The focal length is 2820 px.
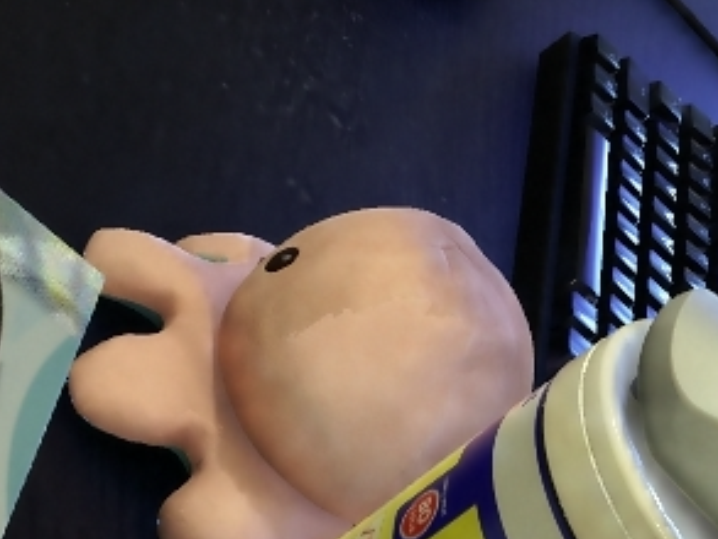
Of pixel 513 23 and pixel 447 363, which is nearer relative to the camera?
pixel 447 363

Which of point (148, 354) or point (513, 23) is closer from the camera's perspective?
point (148, 354)

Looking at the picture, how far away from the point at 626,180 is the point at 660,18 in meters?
0.231

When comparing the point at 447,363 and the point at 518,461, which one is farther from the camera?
the point at 447,363

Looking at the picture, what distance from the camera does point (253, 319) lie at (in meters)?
0.910

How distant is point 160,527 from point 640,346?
0.214m

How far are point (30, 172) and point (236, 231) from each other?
101 millimetres

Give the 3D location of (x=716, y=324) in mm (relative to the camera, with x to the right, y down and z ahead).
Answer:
(94, 15, 746)

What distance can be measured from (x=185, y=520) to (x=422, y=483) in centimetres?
13.7

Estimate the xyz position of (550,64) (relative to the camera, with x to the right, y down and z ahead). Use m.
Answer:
(0.087, -0.093, 1.292)

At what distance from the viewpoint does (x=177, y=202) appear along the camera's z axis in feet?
3.403

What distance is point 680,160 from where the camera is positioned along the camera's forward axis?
50.38 inches

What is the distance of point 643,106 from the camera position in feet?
4.193

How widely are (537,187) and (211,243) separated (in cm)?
25.2

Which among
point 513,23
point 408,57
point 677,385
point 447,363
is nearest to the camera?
point 677,385

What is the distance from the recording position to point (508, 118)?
49.59 inches

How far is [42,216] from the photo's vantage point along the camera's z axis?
97.3cm

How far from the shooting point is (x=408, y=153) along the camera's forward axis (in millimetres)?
1179

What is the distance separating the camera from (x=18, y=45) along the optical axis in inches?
40.18

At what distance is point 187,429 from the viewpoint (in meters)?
0.919

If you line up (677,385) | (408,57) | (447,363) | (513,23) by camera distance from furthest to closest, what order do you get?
(513,23) > (408,57) > (447,363) > (677,385)

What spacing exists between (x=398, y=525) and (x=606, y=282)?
399mm

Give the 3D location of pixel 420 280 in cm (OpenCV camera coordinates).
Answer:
(2.0, 0.4, 90.6)
